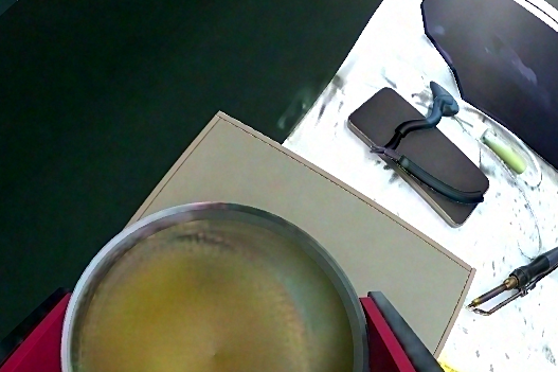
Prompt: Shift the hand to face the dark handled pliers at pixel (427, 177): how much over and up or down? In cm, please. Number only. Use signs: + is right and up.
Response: (18.1, 0.4)

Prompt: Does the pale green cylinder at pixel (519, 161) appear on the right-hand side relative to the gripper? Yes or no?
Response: Yes

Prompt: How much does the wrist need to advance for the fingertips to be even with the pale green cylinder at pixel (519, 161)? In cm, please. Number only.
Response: 25.8

